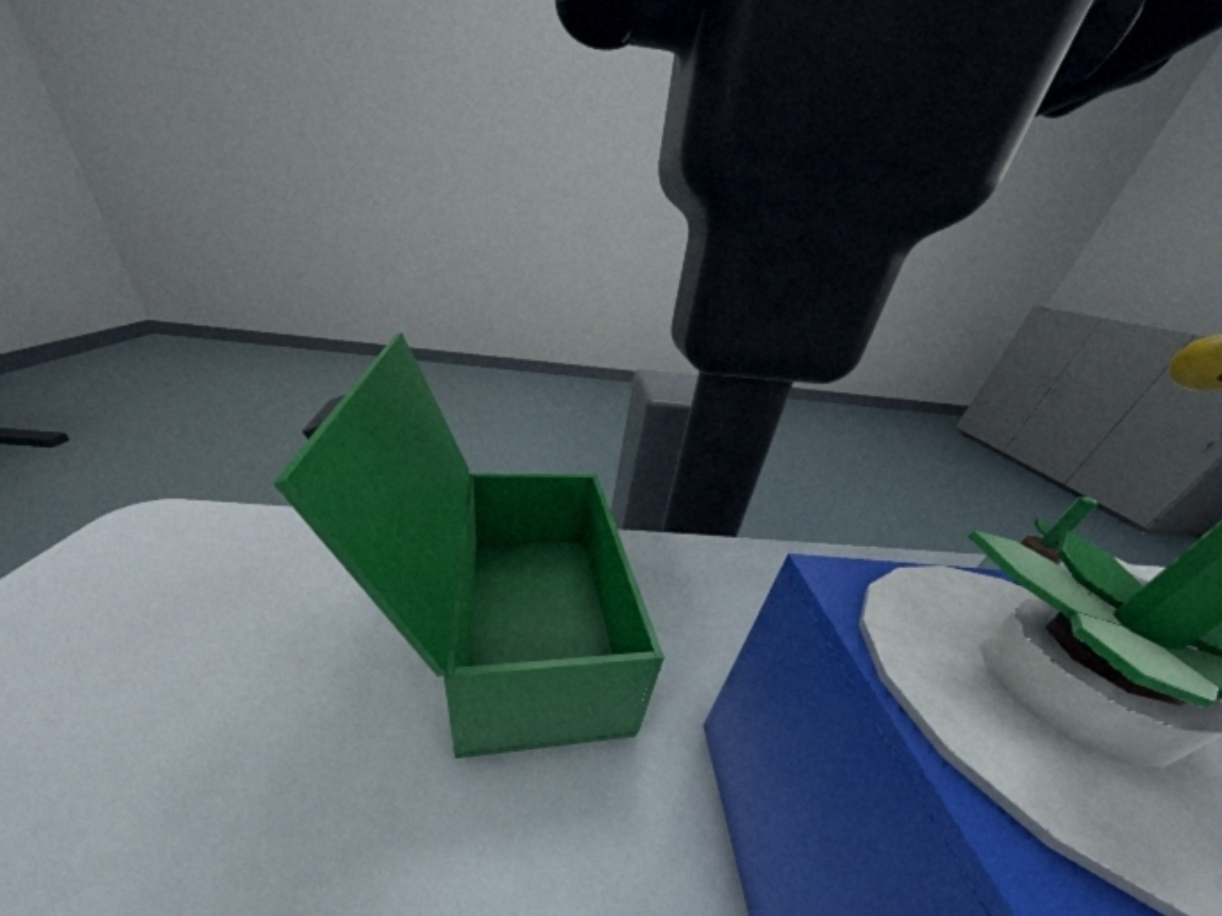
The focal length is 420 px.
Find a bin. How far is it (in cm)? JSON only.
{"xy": [400, 485], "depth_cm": 18.0}
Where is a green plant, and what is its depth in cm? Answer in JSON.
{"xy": [1173, 770], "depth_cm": 10.3}
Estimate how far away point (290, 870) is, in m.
0.170
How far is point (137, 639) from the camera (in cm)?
24.5
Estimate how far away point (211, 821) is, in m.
0.180
